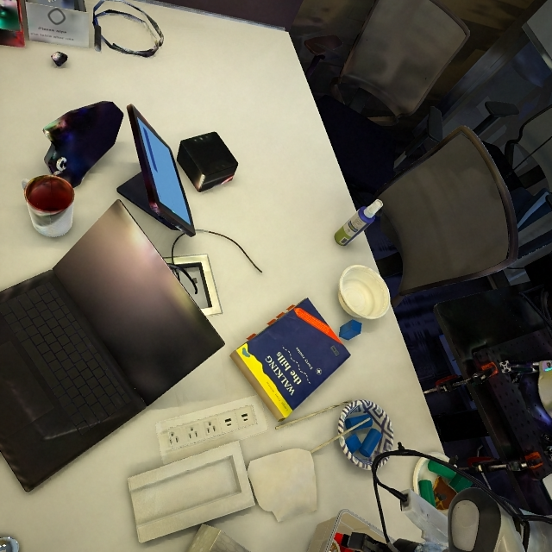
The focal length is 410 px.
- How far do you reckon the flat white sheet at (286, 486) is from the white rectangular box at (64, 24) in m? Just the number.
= 1.245
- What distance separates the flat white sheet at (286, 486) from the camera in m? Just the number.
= 0.841
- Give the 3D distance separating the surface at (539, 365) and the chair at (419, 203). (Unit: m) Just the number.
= 0.629
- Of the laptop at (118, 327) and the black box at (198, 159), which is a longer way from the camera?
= black box
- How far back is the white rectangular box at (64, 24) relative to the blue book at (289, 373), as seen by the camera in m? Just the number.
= 0.151
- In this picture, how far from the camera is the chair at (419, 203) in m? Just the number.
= 1.414
